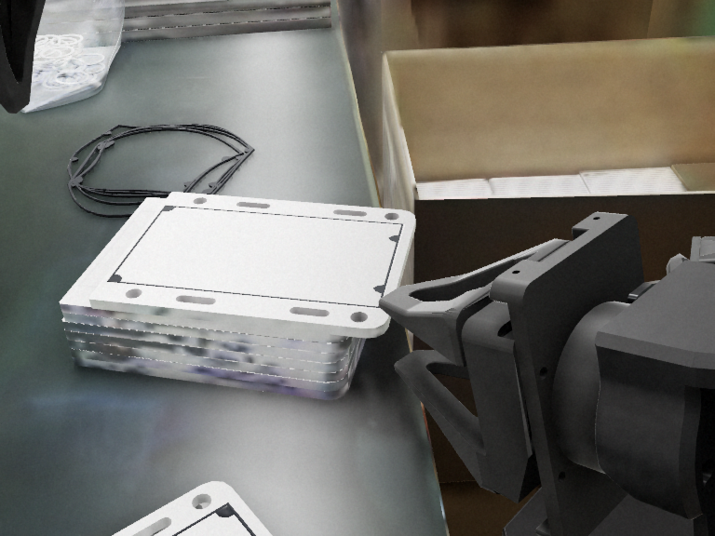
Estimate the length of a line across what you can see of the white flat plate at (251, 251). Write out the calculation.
Real size ≈ 13.3 cm
Opposite edges: (137, 244), (388, 265)
Size in the image = sqrt((388 - 137)^2 + (265 - 244)^2) = 252 px
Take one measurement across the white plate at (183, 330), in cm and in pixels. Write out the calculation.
Real size ≈ 14.3 cm
Opposite edges: (65, 321), (349, 345)
Size in the image = sqrt((349 - 65)^2 + (345 - 321)^2) = 285 px
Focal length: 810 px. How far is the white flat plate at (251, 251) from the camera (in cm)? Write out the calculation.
Depth = focal length * real size / size in the image = 810 * 13.3 / 252 = 42.8 cm
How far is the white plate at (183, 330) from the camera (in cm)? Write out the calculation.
Depth = focal length * real size / size in the image = 810 * 14.3 / 285 = 40.6 cm
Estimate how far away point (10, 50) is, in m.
0.412
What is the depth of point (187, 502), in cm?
33.1
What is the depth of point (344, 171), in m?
0.585
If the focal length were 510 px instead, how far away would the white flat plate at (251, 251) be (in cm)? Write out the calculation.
Depth = focal length * real size / size in the image = 510 * 13.3 / 252 = 26.9 cm
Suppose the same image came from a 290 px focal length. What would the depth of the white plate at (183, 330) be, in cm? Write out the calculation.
Depth = focal length * real size / size in the image = 290 * 14.3 / 285 = 14.6 cm
